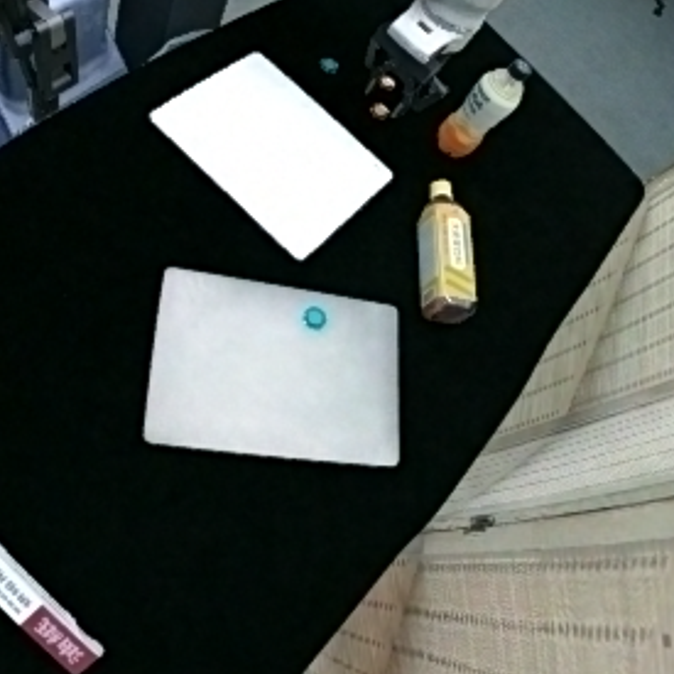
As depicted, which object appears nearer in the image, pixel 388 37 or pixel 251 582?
pixel 251 582

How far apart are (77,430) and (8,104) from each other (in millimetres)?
576

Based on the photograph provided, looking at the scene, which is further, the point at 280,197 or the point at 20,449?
the point at 280,197

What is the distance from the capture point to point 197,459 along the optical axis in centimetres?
66.1

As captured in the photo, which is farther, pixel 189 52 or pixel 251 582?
pixel 189 52

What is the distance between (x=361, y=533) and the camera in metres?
0.700

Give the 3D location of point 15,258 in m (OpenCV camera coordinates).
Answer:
(-0.380, -0.092, 0.653)

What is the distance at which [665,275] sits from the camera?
39.94 inches

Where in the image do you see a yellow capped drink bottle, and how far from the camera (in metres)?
(447, 290), 0.780 metres

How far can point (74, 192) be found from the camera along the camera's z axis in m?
0.704

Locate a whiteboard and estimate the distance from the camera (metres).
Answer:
(290,160), 0.827 metres

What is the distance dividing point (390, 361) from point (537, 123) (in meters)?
0.609

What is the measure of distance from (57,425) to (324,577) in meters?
0.344

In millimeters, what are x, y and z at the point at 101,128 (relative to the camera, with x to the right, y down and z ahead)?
(-315, -275, 744)

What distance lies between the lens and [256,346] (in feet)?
2.344

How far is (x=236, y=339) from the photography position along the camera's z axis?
0.709 metres

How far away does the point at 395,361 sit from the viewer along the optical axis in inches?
30.35

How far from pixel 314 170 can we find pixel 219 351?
0.304m

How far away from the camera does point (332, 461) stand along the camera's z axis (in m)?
0.701

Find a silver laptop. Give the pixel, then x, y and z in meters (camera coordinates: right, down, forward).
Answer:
(251,390), at (-0.098, 0.061, 0.695)
